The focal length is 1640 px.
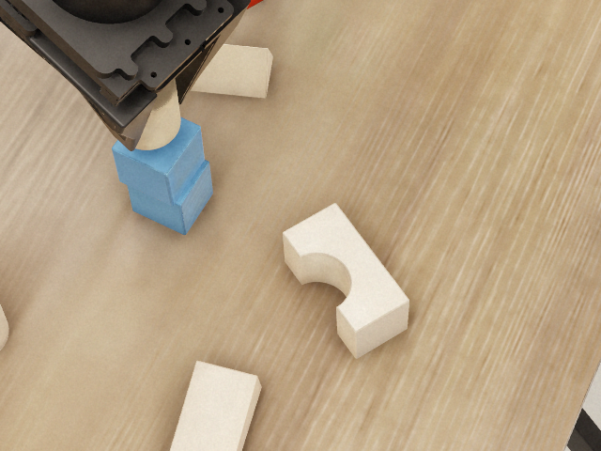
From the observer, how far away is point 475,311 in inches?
30.04

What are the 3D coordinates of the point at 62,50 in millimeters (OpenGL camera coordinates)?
(-92, 68, -637)

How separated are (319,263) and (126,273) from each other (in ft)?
0.309

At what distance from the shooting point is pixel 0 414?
74.3 centimetres

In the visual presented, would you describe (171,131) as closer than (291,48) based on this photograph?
Yes

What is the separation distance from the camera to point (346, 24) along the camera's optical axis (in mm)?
847

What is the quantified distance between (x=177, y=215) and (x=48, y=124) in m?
0.096

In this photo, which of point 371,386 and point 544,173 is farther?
point 544,173

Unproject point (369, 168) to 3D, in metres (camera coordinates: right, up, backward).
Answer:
(0.034, 0.028, -0.803)

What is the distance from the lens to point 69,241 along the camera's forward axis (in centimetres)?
78.7

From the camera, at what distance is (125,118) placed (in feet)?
2.134

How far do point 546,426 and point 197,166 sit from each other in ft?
0.655

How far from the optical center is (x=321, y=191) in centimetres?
79.7

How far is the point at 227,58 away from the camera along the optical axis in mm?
817

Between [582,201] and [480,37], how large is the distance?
0.108 meters

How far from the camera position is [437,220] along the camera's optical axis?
78.8 centimetres

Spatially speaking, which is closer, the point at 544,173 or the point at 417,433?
the point at 417,433
